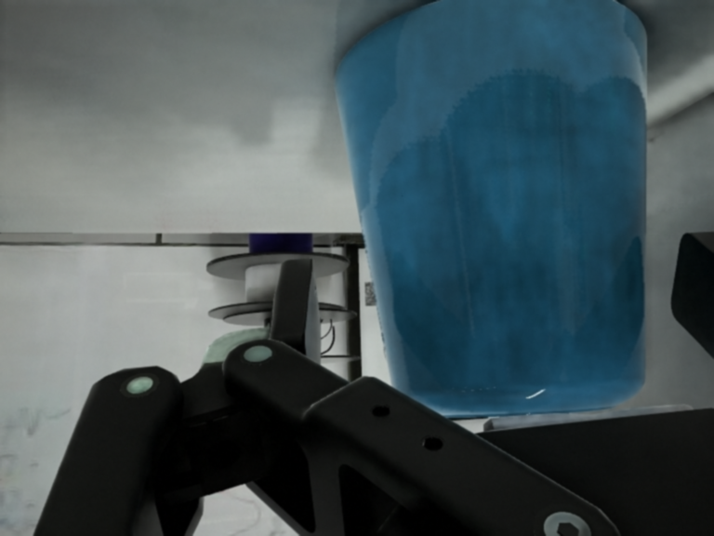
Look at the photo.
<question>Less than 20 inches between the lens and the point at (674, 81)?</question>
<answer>Yes</answer>
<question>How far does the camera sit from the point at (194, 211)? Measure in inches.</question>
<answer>11.1 inches</answer>
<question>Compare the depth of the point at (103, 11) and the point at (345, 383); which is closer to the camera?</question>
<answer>The point at (345, 383)</answer>
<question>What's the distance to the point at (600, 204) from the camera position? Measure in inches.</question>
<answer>5.2 inches</answer>
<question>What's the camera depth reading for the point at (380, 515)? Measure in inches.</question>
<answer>3.8 inches</answer>
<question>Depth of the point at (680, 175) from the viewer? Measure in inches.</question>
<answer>8.1 inches</answer>
